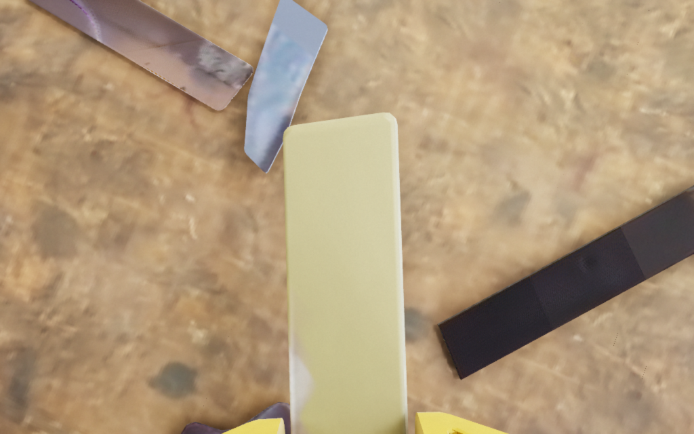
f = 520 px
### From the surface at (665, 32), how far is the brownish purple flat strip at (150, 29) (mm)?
Approx. 137 millimeters.

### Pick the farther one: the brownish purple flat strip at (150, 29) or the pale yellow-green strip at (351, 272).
The brownish purple flat strip.

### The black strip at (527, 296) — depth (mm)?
Approx. 135 millimeters.

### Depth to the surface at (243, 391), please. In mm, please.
Approx. 138 millimeters.

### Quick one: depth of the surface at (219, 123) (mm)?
Approx. 141 millimeters.

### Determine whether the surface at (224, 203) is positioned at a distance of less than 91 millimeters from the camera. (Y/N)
N.

